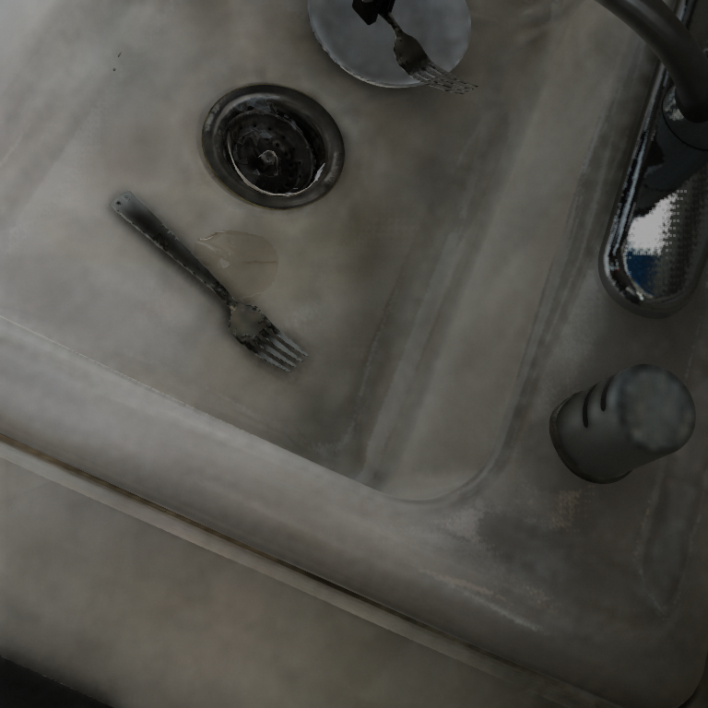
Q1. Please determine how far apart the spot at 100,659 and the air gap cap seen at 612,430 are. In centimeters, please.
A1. About 23.0 centimetres.

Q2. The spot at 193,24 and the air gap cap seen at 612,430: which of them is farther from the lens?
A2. The spot at 193,24.

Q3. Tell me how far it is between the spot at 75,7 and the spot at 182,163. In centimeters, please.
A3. About 14.1 centimetres.

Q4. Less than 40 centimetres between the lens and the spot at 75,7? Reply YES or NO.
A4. NO.

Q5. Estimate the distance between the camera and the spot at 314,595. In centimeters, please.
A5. About 34.2 centimetres.

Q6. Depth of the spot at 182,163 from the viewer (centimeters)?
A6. About 60.5 centimetres.

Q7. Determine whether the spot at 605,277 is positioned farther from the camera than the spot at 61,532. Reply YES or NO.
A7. YES.

